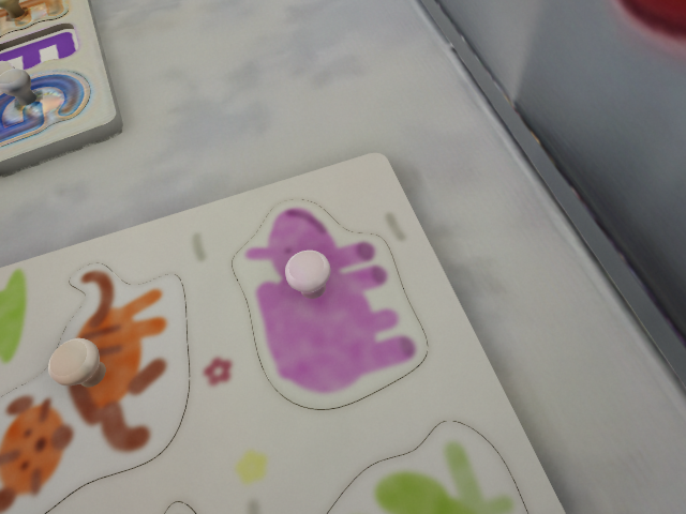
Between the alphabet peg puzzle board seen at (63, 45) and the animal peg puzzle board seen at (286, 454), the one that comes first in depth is the animal peg puzzle board.
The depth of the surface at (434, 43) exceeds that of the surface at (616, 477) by 3.8 inches.
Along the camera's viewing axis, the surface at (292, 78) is 8.3 inches out.
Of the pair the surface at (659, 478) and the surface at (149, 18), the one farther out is the surface at (149, 18).
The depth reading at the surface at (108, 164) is 7.6 inches.
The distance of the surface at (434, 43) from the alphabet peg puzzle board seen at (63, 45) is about 6.8 inches.
